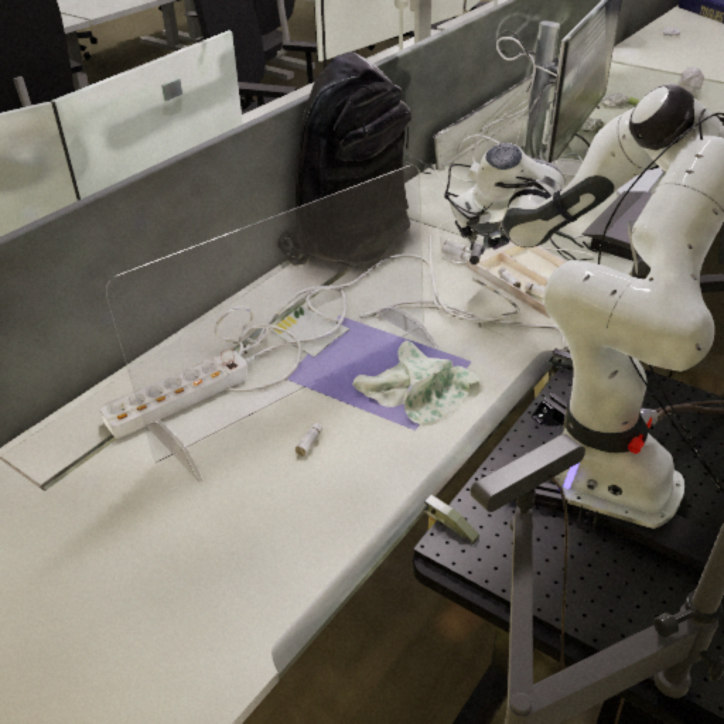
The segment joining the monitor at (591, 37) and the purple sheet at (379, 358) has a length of 1.25 metres.
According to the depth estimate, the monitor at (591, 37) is 2.30 metres from the camera.
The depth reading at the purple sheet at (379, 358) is 1.76 metres.
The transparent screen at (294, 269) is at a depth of 1.54 metres.
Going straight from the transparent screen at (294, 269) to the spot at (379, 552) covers 0.56 metres.
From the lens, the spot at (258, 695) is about 1.15 metres away.
